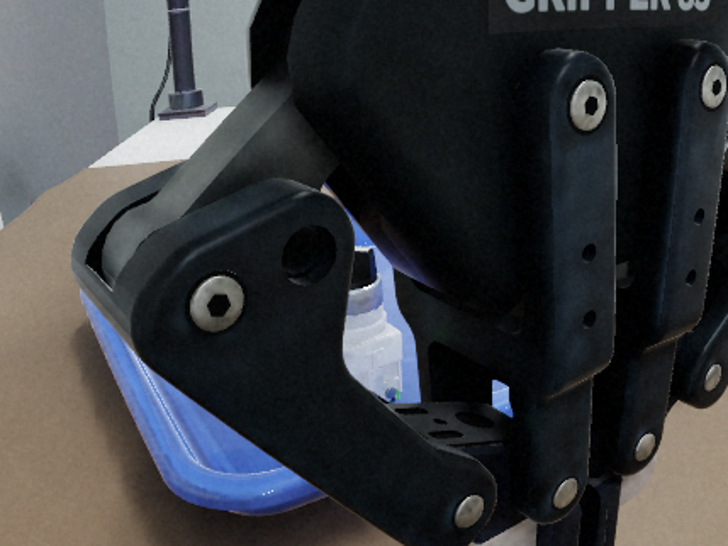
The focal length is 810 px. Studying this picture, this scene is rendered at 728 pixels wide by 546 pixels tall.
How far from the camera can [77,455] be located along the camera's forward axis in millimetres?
337

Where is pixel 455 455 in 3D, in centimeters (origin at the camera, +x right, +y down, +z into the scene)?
(1.1, 2.2, 9.7)

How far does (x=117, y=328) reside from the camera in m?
0.075

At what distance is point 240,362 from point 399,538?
0.113 ft

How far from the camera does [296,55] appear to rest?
0.257 ft

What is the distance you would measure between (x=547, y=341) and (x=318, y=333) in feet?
0.102

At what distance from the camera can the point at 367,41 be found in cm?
7.7

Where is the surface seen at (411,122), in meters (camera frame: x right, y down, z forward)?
(0.005, -0.015, 0.082)

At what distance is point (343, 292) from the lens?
0.080m

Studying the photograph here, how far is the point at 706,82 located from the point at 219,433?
0.283 m

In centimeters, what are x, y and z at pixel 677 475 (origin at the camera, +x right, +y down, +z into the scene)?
(12.1, 7.9, 29.0)

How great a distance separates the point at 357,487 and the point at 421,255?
0.028 metres

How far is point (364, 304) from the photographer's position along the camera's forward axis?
32.6cm

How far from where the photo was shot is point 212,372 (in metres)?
0.074

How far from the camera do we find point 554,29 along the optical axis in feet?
0.290

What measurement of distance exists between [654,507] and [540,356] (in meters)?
0.210

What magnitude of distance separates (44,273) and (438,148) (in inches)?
20.65

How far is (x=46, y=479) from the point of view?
1.055 feet
